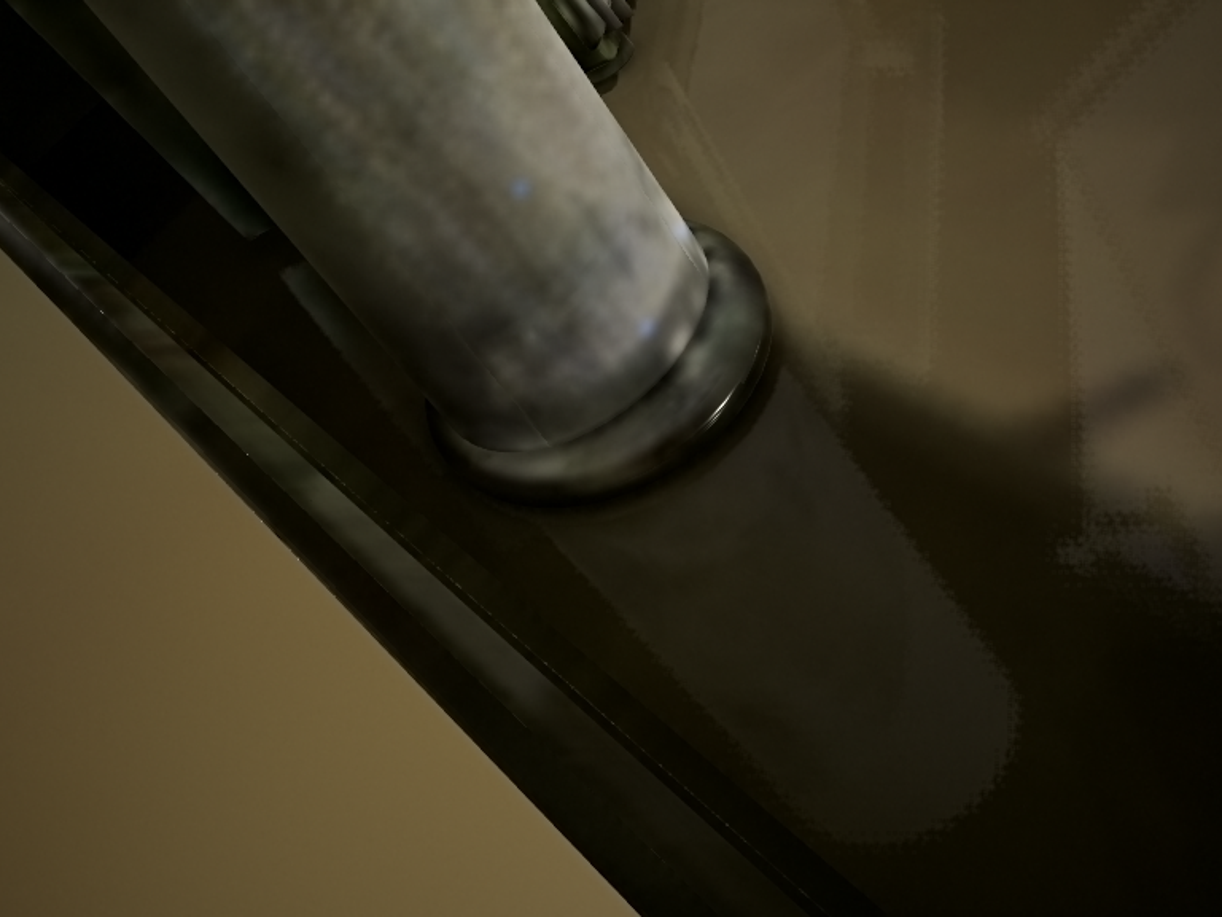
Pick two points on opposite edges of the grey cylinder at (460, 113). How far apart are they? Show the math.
Physical span ≈ 12.5 cm
Edges: (300, 252), (556, 32)
Apparent span = sqrt((556 - 300)^2 + (252 - 32)^2) = 338 px
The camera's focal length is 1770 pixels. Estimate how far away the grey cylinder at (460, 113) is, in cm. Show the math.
Distance = focal length * physical span / apparent span = 1770 * 12.5 / 338 = 65.5 cm
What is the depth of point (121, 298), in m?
0.823
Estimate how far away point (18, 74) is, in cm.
129.3
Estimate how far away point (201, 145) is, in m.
0.948
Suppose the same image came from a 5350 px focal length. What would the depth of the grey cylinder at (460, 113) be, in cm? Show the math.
Distance = focal length * physical span / apparent span = 5350 * 12.5 / 338 = 197.9 cm
